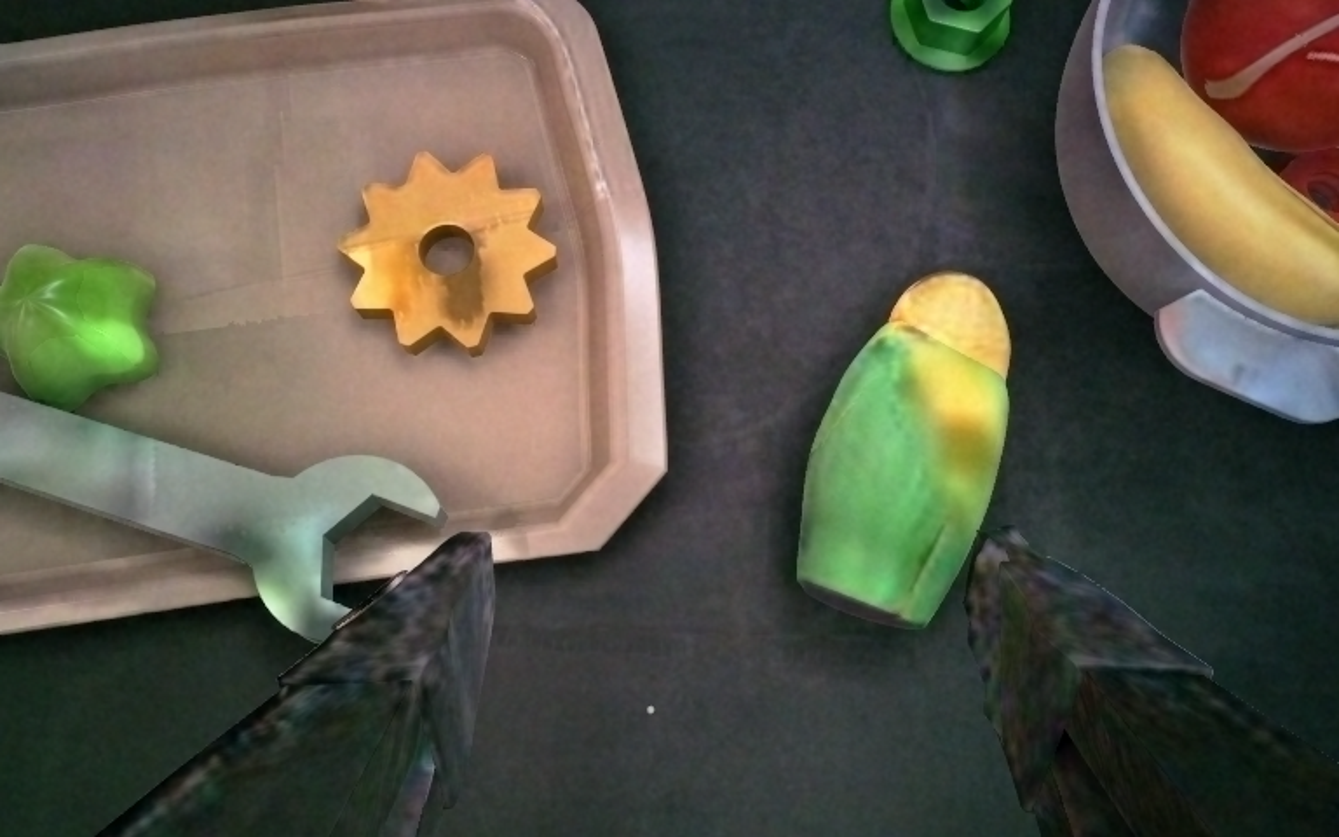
Prompt: Width of the green toy vegetable at (877,449) please.
Response: Approximately 0.040 m.

Prompt: From where this photo was taken, how far away is the green toy vegetable at (877,449)?
Response: Approximately 0.236 m.

Prompt: Measure longest side of the green toy vegetable at (877,449).
Response: Approximately 0.083 m.

